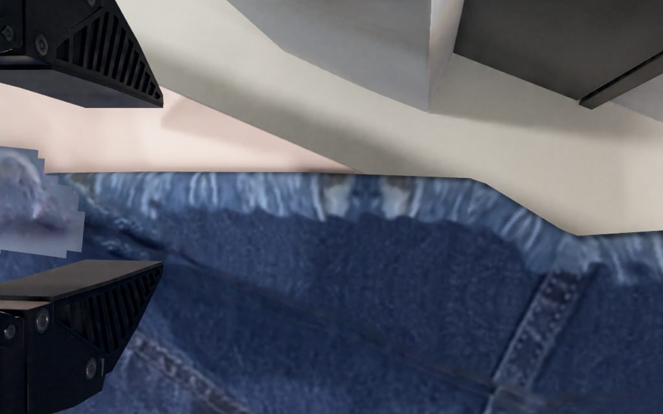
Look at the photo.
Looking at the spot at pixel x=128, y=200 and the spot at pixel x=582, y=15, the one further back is the spot at pixel x=582, y=15.
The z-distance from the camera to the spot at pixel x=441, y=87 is 946 mm.
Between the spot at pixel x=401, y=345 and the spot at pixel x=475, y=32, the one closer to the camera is the spot at pixel x=401, y=345.
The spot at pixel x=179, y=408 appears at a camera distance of 220 mm.
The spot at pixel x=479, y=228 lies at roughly 202 mm from the camera.
